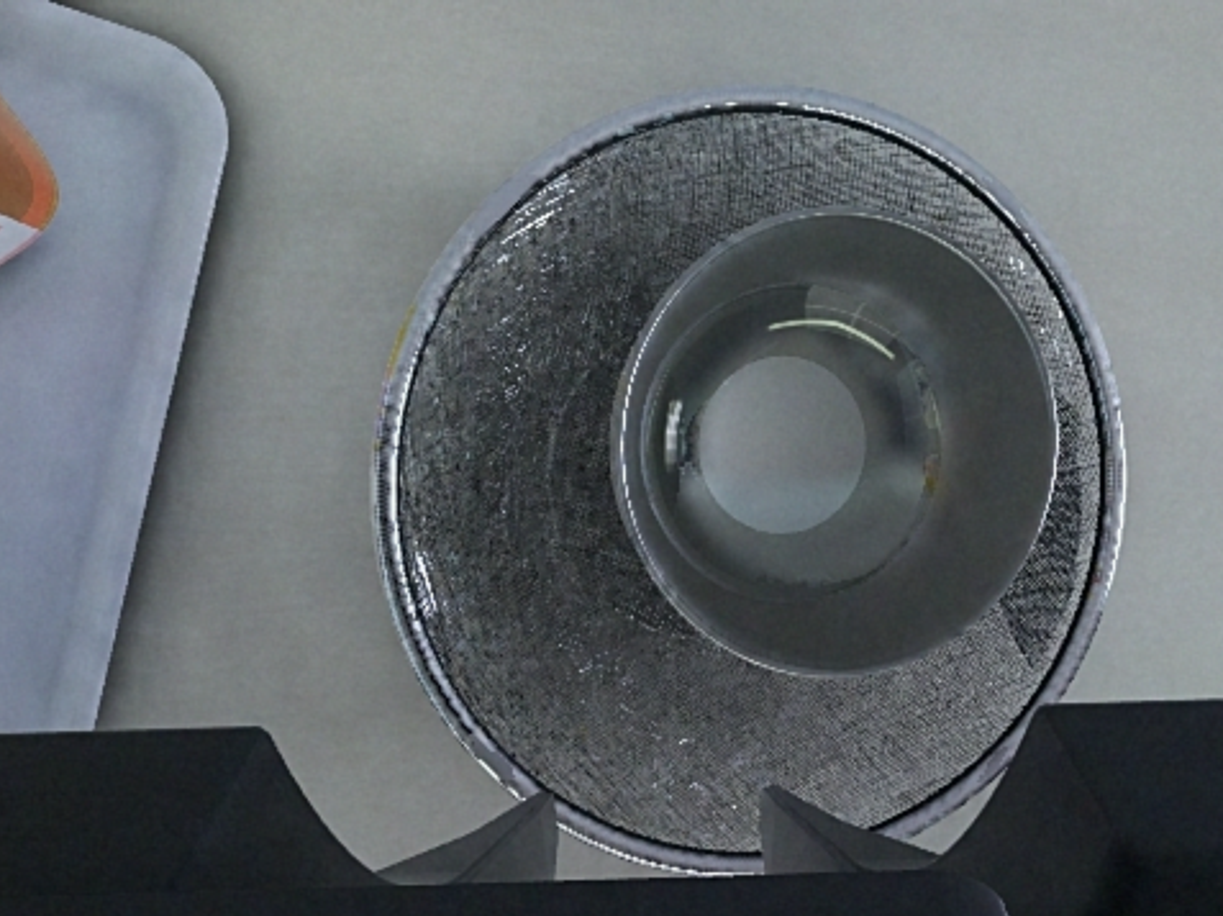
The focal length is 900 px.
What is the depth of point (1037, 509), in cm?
27.1
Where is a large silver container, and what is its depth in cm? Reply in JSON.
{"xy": [398, 573], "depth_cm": 22.6}
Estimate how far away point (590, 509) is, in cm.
30.5
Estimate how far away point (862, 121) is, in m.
0.247
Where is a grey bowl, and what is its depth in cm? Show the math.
Position in the image: (752, 458)
Opposite edges: (671, 605), (999, 277)
Size in pixels = √((999 − 671)² + (605 − 277)²) = 464 px
Real size ≈ 13.5 cm
Distance = focal length × real size ÷ size in pixels = 900 × 13.5 ÷ 464 = 26.2 cm
